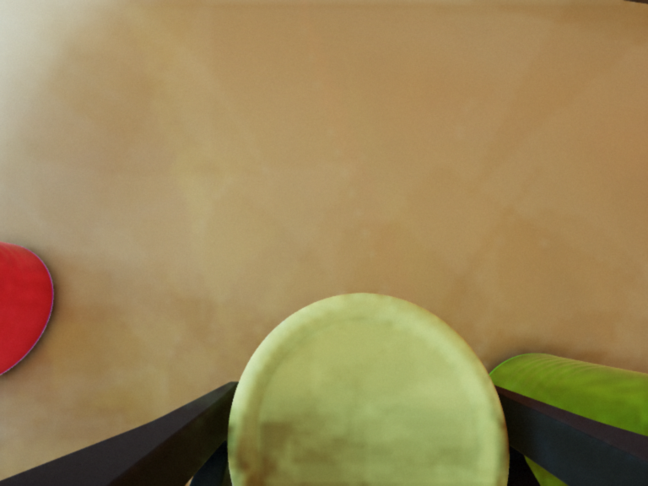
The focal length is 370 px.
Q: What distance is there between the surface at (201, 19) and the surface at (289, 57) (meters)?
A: 0.073 metres.
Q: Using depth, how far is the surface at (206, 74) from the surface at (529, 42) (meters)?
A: 0.230 metres.
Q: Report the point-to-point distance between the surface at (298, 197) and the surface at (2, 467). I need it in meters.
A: 0.195 metres.
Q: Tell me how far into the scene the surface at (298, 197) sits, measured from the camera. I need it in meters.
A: 0.219 metres.
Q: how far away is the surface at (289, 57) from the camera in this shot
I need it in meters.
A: 0.254 metres.
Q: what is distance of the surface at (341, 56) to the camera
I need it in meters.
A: 0.255 metres.
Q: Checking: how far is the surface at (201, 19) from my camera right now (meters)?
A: 0.264 metres.
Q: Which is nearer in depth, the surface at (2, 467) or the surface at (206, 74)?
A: The surface at (2, 467).
